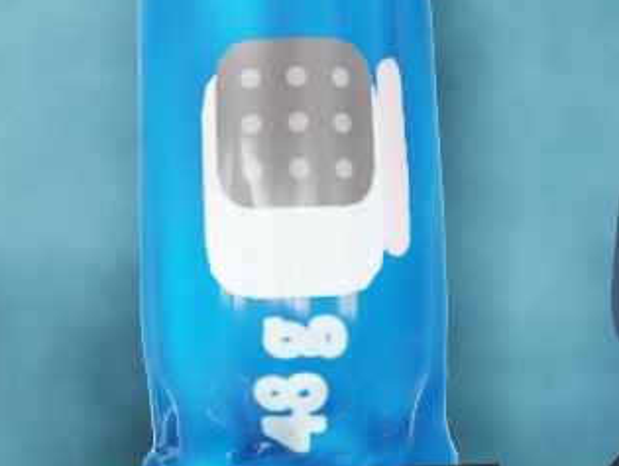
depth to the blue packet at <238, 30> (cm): 14.8
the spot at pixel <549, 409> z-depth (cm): 18.6
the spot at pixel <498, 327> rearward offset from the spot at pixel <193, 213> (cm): 3.7
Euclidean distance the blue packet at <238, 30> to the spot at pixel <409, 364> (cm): 4.9
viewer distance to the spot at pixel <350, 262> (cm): 14.6
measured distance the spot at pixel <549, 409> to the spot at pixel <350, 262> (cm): 5.7
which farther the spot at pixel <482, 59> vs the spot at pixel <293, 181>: spot at pixel <482, 59>
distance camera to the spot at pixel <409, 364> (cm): 15.2
